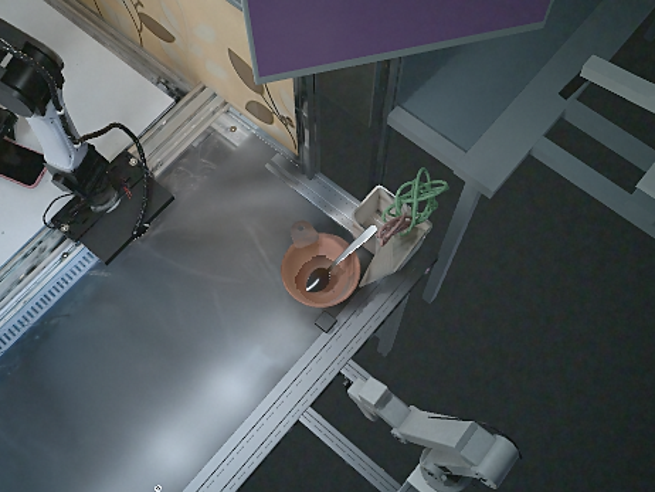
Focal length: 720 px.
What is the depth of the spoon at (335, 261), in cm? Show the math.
Real size ≈ 16.8 cm
Endpoints: (307, 290), (372, 225)
Size in the image = √((372 − 307)² + (290 − 225)²) = 92 px
Distance = focal length × real size ÷ size in the image = 720 × 16.8 ÷ 92 = 131.5 cm
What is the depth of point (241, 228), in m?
1.349
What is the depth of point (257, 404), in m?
1.232
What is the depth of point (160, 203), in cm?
135.6
